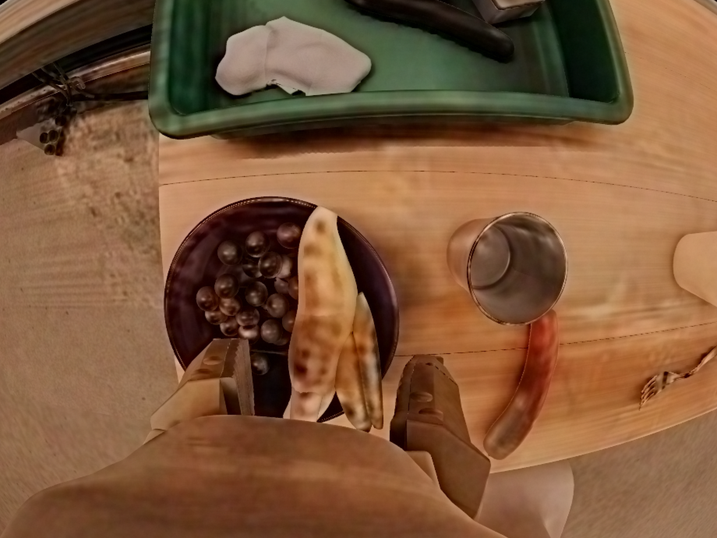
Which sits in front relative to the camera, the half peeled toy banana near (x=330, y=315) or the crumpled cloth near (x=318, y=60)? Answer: half peeled toy banana
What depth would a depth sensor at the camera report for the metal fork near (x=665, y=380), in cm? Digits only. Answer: 31.2
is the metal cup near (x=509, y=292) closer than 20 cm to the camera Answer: No
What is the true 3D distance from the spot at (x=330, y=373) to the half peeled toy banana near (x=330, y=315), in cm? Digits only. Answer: 3.7
